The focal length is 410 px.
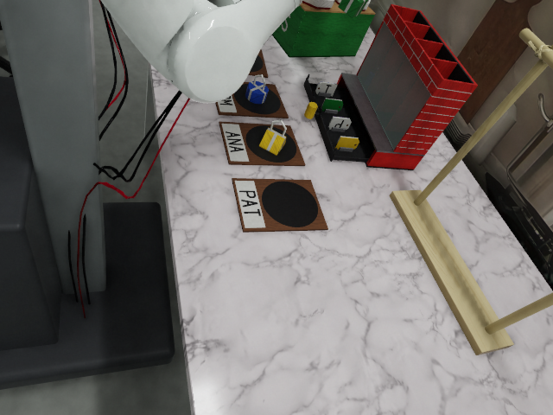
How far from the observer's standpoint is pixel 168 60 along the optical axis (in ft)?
1.434

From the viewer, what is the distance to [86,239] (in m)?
0.961

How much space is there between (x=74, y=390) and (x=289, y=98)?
3.137 feet

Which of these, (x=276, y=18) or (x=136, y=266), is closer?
(x=276, y=18)

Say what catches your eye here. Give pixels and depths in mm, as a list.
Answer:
- red box (396, 94): 850 mm
- blue present (260, 92): 880 mm
- yellow present (274, 139): 801 mm
- ana mat (244, 148): 795 mm
- pat mat (300, 209): 736 mm
- wooden rack (422, 224): 786 mm

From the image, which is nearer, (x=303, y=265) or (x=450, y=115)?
(x=303, y=265)

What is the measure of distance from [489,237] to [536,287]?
124 millimetres

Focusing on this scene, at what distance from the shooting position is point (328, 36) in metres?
1.070

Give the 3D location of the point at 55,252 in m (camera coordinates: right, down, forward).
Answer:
(-0.520, 0.107, 0.972)

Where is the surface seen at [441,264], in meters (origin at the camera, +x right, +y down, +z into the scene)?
(0.294, 0.101, 0.734)

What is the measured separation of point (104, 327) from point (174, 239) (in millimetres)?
624

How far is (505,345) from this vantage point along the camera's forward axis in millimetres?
660

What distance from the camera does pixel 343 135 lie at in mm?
907

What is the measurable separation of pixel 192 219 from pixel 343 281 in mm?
265

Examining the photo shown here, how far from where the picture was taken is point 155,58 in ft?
1.437

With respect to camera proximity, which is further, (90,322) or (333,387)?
(90,322)

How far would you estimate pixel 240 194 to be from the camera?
2.355 feet

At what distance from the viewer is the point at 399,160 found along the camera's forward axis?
34.38 inches
